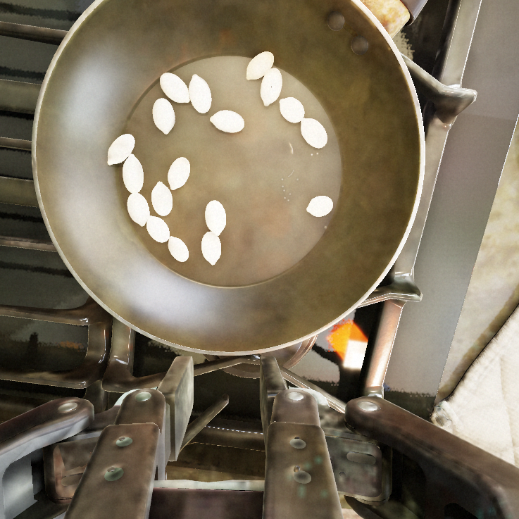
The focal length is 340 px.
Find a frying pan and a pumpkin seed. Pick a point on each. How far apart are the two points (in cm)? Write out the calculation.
Frying pan: at (262, 292), depth ≈ 22.2 cm
Pumpkin seed: at (212, 221), depth ≈ 21.3 cm
Difference across the image ≈ 5.6 cm
Depth difference = 22.2 − 21.3 = 0.9 cm
Straight-line distance = √(difference across the image² + depth difference²) = √(5.6² + 0.9²) = 5.7 cm
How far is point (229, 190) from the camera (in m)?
0.212
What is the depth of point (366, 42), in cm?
16.7
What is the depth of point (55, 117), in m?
0.176
